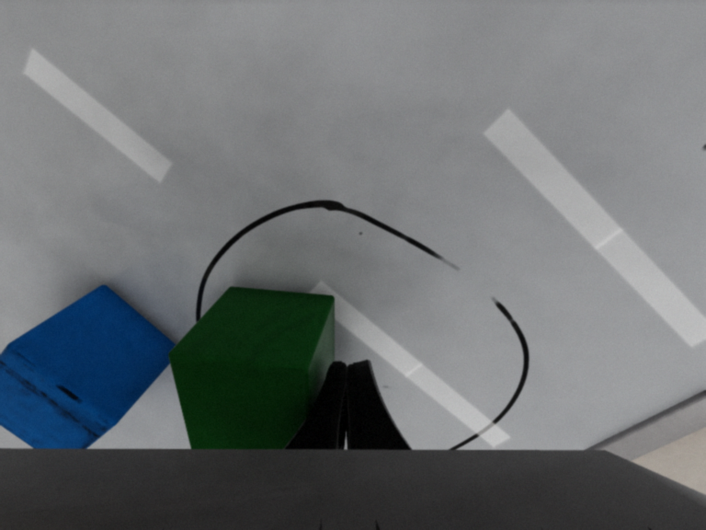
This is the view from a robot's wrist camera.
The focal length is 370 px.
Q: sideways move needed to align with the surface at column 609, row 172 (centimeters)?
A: About 9.0 cm right, I think.
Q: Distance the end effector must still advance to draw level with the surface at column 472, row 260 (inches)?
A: 0.7 in in the pointing direction.
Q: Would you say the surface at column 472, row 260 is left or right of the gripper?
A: From what I can see, right.
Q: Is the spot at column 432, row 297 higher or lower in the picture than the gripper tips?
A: In the picture, the spot at column 432, row 297 appears higher than the gripper tips.
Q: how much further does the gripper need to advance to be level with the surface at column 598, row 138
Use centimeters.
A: 1.4 cm from the fingertips.
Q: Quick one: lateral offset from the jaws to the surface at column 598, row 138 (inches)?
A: Roughly 3.3 in right for the surface at column 598, row 138.
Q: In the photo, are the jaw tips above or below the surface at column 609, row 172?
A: In the photo, the jaw tips are below the surface at column 609, row 172.
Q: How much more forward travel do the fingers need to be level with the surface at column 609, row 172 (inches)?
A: Approx. 0.5 in.
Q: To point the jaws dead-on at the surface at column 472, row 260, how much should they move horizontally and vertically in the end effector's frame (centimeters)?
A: The gripper should go 5.0 cm right and 4.3 cm up.
